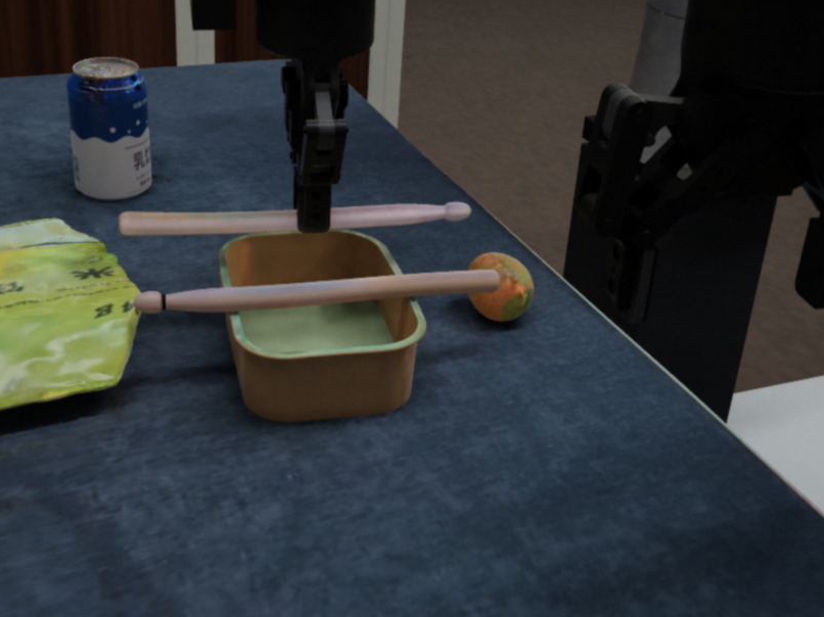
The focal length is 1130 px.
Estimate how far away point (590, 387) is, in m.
0.756
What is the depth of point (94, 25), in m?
1.700
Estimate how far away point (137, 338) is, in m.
0.784
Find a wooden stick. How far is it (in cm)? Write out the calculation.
Location: (132, 224)
Opposite edges: (118, 224), (297, 221)
Size in pixels = sqrt((297 - 118)^2 + (224 - 221)^2) = 179 px
Physical size: about 11.8 cm
Distance from the camera = focal length * physical size / size in pixels = 1130 * 11.8 / 179 = 74.5 cm
